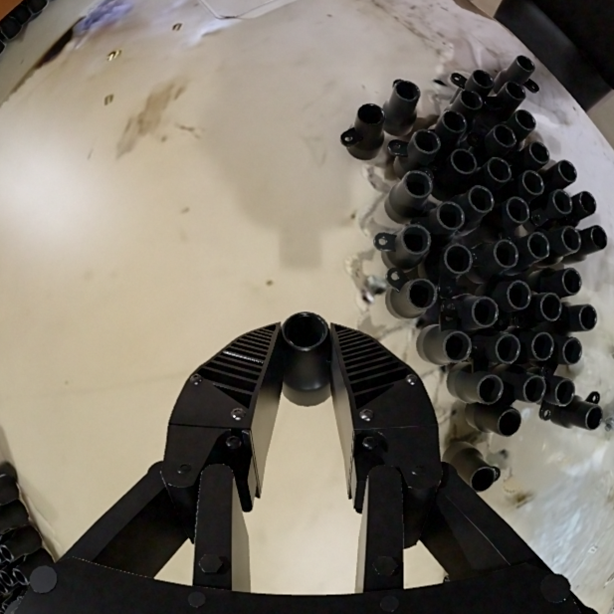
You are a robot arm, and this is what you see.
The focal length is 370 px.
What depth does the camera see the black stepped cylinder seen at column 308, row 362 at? About 13.7 centimetres.
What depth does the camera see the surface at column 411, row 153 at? About 21.1 centimetres.
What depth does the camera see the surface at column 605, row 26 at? About 19.3 centimetres.
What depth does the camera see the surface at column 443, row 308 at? About 20.9 centimetres.
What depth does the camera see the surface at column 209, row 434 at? About 8.4 centimetres.
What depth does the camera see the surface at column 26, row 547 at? About 20.7 centimetres.
